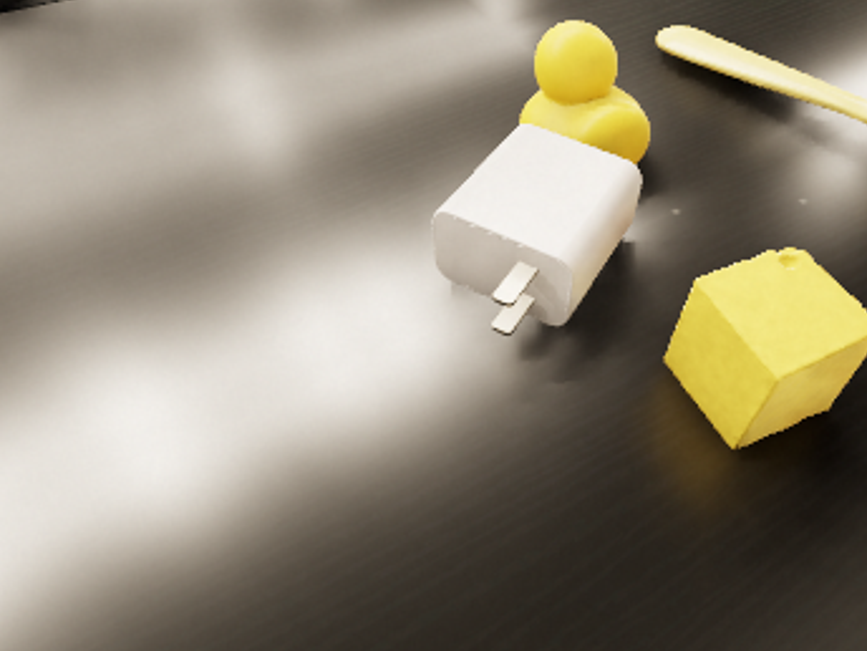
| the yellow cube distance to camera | 16.2 centimetres |
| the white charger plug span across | 4.7 centimetres |
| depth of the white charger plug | 18.7 centimetres |
